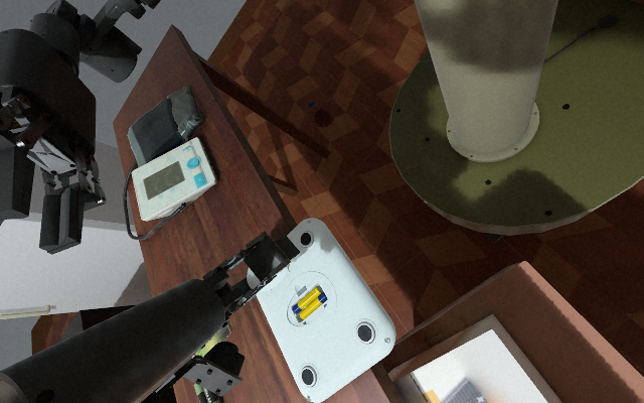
Is it the white blood pressure monitor seen at [171, 177] or the yellow battery seen at [308, 300] that's farther from the camera? The white blood pressure monitor.
I'm about to grab the white blood pressure monitor seen at [171, 177]. How wide is it? Use inches. 5.5 inches.
